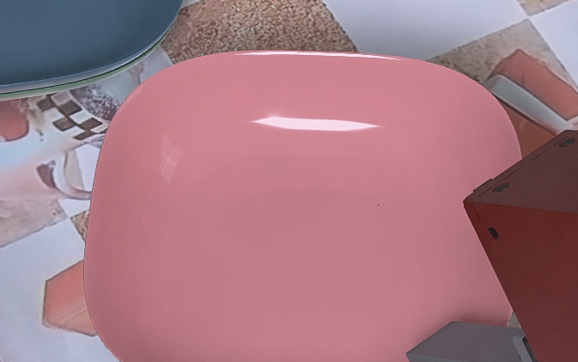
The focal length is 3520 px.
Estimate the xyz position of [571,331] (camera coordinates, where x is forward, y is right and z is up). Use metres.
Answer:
(1.004, 0.081, -0.043)

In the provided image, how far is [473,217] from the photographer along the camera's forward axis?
1016mm

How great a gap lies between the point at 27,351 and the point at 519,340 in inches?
10.49

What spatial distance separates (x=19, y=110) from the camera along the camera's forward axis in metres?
1.32

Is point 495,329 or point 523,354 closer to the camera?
point 523,354

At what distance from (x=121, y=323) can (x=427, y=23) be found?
235 millimetres

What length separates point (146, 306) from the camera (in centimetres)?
117.7

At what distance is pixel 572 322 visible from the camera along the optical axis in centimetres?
100.0

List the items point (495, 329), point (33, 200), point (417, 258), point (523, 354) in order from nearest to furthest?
point (523, 354), point (495, 329), point (417, 258), point (33, 200)

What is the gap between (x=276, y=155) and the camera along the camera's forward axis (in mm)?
1219

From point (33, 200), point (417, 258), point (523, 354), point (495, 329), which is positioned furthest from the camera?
point (33, 200)

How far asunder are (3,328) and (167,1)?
0.14 m

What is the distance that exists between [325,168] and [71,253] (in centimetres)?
11.5

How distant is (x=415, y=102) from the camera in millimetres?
1214

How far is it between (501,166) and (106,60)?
7.40 inches

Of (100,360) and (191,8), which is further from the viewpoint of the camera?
(191,8)

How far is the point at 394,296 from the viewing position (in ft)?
3.88

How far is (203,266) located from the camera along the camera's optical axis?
3.917 feet

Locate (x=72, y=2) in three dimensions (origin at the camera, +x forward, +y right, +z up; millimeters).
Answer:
(1339, -82, 68)

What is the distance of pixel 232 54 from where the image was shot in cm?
121.5

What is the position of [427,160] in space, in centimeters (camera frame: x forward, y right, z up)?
(121.3, 4.8, 0.7)

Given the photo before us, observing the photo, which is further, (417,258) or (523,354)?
(417,258)

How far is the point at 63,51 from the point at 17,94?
41mm
